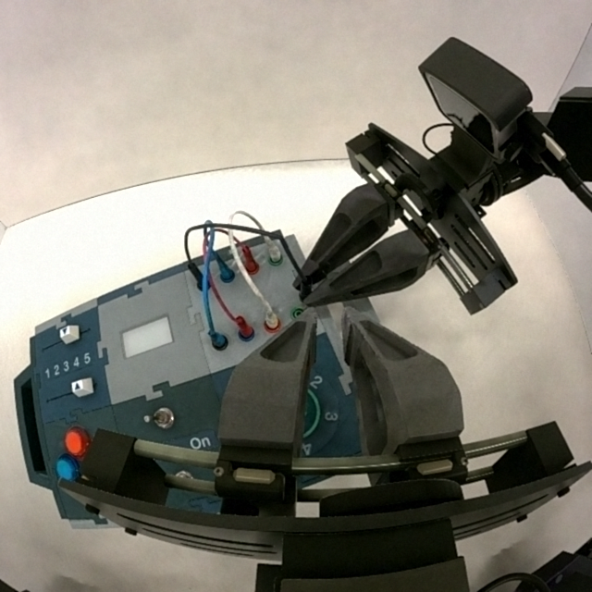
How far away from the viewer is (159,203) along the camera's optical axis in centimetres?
40.4

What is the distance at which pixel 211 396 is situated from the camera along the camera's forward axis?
0.213 m

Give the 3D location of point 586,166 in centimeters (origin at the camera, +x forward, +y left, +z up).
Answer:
(10.6, -19.0, 8.4)

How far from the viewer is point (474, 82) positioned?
2.96 inches

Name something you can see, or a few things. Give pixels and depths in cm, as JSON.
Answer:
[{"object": "white wire", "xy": [235, 256], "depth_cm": 16.3}, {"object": "black wire", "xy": [240, 227], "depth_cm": 15.1}, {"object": "blue wire", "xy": [205, 291], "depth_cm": 15.7}]

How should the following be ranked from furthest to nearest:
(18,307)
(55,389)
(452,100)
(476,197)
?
(18,307) > (55,389) > (476,197) > (452,100)

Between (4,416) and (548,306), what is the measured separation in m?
0.882

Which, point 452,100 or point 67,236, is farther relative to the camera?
point 67,236

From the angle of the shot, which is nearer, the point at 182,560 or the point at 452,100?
the point at 452,100

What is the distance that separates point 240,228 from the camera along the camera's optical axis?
151 millimetres

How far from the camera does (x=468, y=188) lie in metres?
0.137

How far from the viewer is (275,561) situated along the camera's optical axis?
0.219 meters

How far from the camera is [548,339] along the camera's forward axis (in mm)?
316

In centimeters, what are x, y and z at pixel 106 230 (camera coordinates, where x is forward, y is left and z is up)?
(38.6, 30.2, 10.4)

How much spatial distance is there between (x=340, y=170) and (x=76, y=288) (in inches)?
17.70

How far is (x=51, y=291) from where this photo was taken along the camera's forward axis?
13.54 inches

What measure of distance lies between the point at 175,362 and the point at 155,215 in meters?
0.270

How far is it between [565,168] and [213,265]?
264 mm
